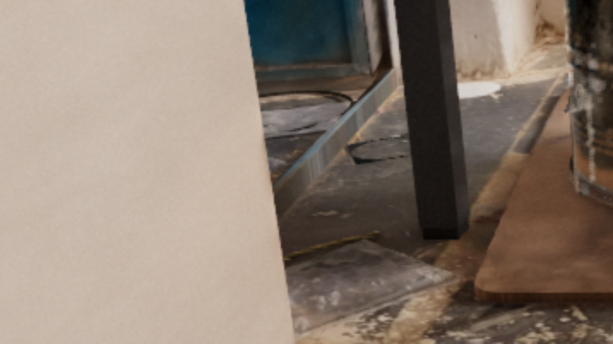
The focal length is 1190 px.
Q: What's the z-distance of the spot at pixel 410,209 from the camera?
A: 1.60 meters
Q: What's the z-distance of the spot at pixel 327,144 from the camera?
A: 1.86 meters
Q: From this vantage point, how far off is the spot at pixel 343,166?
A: 1.84 meters
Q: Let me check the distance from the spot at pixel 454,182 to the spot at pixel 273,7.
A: 0.98 meters
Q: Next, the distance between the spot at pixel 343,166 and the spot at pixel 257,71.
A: 0.60 meters
